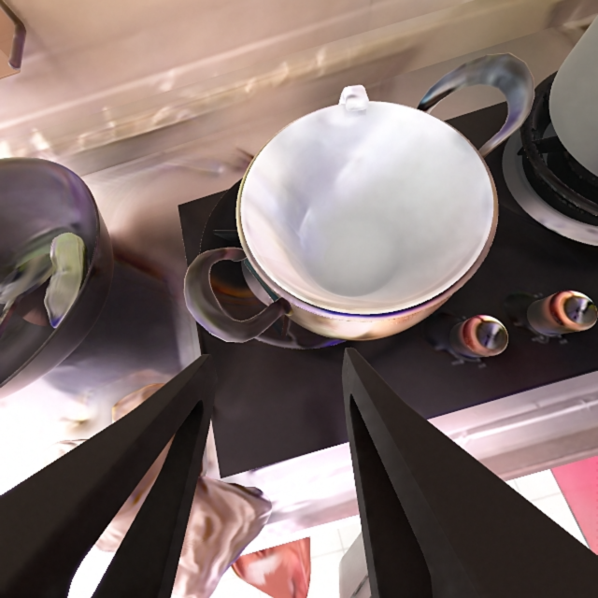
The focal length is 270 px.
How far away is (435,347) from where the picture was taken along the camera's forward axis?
311mm

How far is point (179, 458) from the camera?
0.254ft

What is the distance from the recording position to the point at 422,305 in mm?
165

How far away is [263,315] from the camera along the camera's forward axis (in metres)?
0.172

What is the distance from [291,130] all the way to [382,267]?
0.147 m

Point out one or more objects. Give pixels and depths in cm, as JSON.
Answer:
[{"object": "hob knob", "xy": [551, 320], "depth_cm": 27.6}, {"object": "white plastic container", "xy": [333, 229], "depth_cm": 28.6}]

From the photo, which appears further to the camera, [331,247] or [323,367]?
[323,367]

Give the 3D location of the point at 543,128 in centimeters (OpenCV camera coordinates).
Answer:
(31.5, -22.0, 34.4)

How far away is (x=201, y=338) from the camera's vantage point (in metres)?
0.347

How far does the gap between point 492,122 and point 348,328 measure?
16.76 inches

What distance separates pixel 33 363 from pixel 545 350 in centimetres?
52.5

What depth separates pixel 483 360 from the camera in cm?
30.1

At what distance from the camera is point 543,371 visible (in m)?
0.291

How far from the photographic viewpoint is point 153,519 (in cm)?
6.9

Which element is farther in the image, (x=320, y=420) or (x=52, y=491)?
(x=320, y=420)

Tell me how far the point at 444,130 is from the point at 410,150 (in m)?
0.027

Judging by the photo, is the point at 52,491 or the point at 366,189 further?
the point at 366,189

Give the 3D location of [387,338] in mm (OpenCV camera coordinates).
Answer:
(106, 48, 320)
